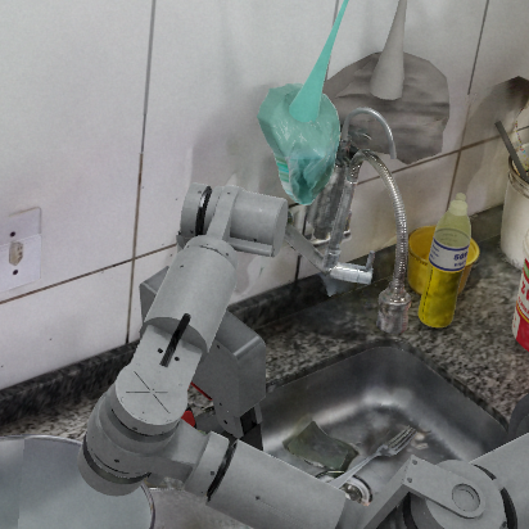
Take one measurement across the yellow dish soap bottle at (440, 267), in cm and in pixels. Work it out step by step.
Physical span ≈ 5.7 cm
Edge pixels: (427, 265), (463, 273)
Span in the image = √((463 - 427)² + (273 - 265)²) = 37 px
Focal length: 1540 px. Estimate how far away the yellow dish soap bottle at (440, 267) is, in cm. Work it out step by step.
Distance from the camera = focal length × physical span / span in the image = 1540 × 5.7 / 37 = 237.2 cm
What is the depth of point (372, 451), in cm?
239.9
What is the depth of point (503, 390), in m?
2.354
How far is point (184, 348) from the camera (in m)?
1.542
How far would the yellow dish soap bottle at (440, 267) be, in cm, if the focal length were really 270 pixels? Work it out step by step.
Distance from the camera = focal length × physical span / span in the image = 270 × 5.7 / 37 = 41.6 cm
